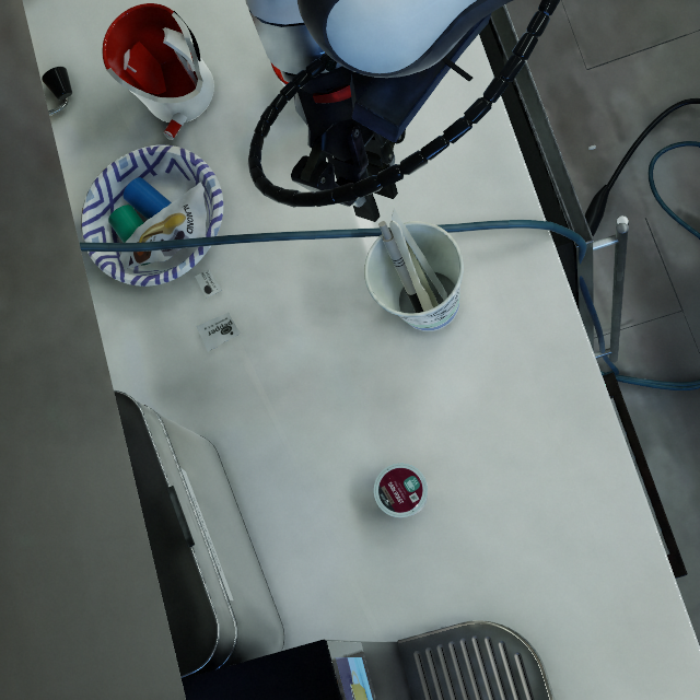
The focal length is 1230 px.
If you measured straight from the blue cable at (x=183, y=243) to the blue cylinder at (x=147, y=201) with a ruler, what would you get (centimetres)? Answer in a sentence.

The 3D distance between the blue cable at (x=183, y=243) and the blue cylinder at (x=147, y=201) comes to 15.8 cm.

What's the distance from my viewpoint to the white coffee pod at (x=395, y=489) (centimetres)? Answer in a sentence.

Relative to the camera, the white coffee pod at (x=395, y=489) sits at a depth of 112.1 cm.

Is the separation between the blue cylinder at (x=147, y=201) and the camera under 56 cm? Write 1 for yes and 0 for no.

0

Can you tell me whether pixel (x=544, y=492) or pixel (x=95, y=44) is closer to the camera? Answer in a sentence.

Between pixel (x=544, y=492) and pixel (x=95, y=44), the one that comes first in depth is pixel (x=544, y=492).

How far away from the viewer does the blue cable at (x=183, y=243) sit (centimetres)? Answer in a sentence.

The estimated depth of the blue cable at (x=183, y=243) from the camera is 111.5 cm.

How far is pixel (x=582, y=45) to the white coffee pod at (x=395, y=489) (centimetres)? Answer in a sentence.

Measured in 3D, the distance from pixel (x=582, y=45) to the white coffee pod at (x=395, y=489) is 128.9 cm.

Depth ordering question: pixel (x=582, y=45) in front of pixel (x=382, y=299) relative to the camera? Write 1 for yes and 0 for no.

0

